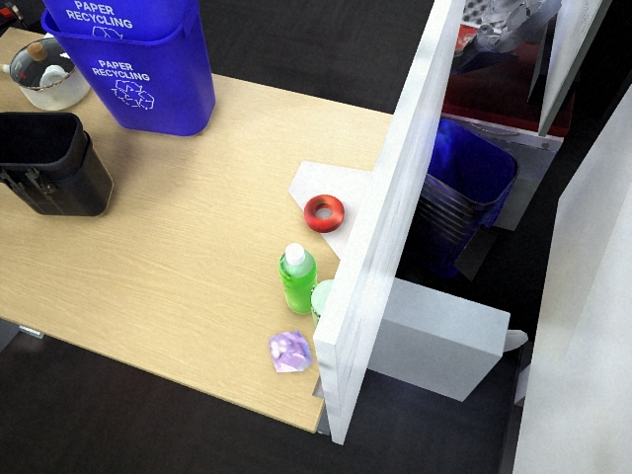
Pick the farther one: the glass saucepan lid at <42, 56> or the blue recycling bin at <173, 82>.
=> glass saucepan lid
Estimate the camera's range to the red orange tape roll at <337, 209>. (Unit: mm) Just the number.
=> 1137
Estimate the distance from the camera to the black waste bin at <87, 190>. (Unit: mm) Just the number.
=> 1093
The white saucepan at <78, 90> vs the surface at <72, 424>, which is nearer the lens?
=> white saucepan at <78, 90>
